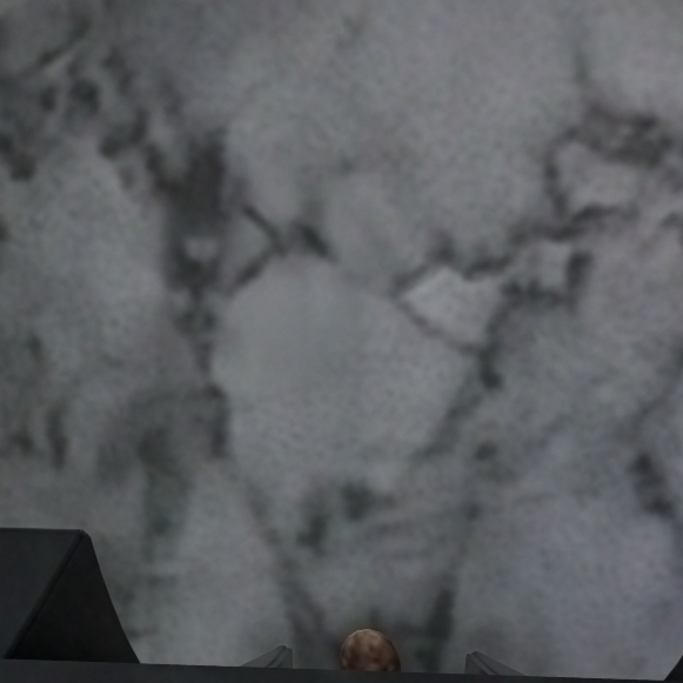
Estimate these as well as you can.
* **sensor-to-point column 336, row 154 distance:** 14.3 centimeters.
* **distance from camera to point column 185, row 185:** 14.5 centimeters.
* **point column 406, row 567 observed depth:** 15.3 centimeters.
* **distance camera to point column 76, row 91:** 14.4 centimeters.
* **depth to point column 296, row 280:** 14.7 centimeters.
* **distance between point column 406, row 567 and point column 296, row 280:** 6.1 centimeters.
